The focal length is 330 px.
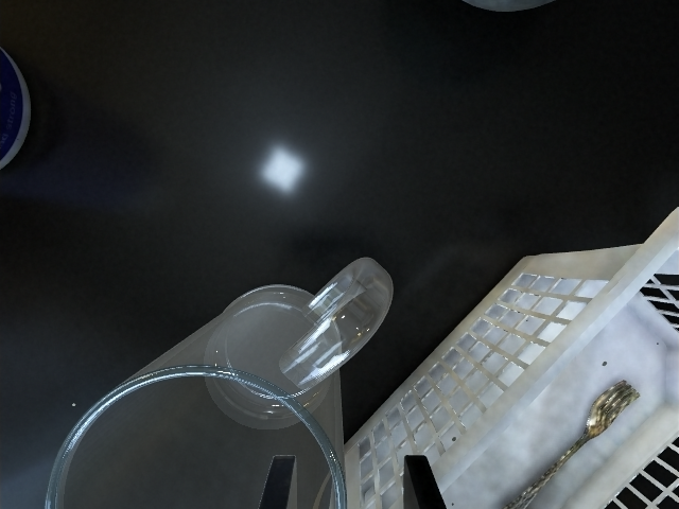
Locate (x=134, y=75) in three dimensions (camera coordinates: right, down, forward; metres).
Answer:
(-0.146, -0.127, 0.234)

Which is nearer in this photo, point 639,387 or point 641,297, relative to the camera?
point 641,297

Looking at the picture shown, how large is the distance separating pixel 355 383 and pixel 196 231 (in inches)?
6.43

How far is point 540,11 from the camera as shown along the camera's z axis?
24.0 centimetres

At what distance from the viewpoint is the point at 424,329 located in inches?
9.75

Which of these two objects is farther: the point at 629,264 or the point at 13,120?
the point at 13,120

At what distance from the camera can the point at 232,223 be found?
0.788 feet

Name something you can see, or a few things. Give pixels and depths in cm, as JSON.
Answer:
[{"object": "fork", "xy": [599, 421], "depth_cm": 24.7}]

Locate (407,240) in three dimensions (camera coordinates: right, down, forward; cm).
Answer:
(5.1, -1.1, 24.4)

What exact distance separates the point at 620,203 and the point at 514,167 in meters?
0.09

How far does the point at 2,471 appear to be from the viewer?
0.24 metres

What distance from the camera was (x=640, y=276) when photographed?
0.13 m

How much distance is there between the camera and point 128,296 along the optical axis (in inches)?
9.46

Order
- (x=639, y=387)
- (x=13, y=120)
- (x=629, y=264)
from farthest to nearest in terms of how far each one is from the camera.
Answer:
(x=639, y=387) > (x=13, y=120) > (x=629, y=264)

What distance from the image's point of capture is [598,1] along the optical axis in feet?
0.79

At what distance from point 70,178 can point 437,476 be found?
0.29 m

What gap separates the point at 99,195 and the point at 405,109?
0.758 ft

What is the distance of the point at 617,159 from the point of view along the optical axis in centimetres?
24.6
